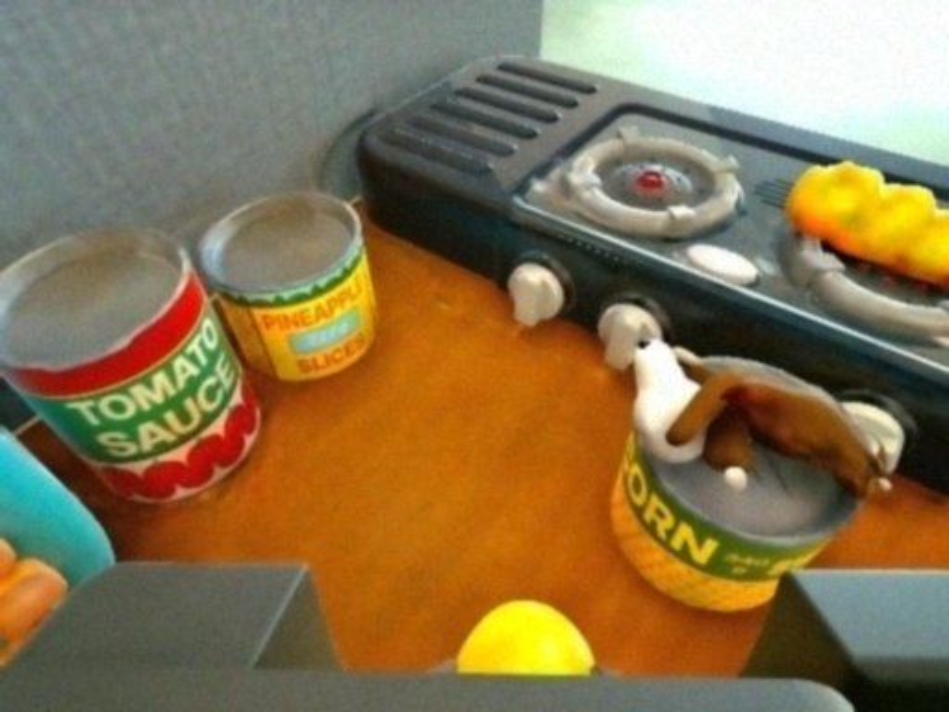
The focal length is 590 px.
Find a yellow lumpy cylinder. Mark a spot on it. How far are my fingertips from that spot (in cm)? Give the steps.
Where the fingertips would meet: pixel (518, 676), depth ~ 14.6 cm
Yellow lumpy cylinder: pixel (898, 232), depth ~ 23.3 cm
Ahead = object depth - fingertip depth = 23.3 - 14.6 = 8.7 cm
Right of the fingertips ~ 15.7 cm
Down from the fingertips ~ -12.9 cm
Straight-line distance = sqrt(ahead**2 + right**2 + down**2) = sqrt(8.7**2 + 15.7**2 + (-12.9)**2) = 22.1 cm
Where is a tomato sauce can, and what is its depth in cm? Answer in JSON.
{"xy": [154, 423], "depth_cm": 19.9}
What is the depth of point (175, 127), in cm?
26.7
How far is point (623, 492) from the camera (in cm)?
20.2
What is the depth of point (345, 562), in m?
0.213
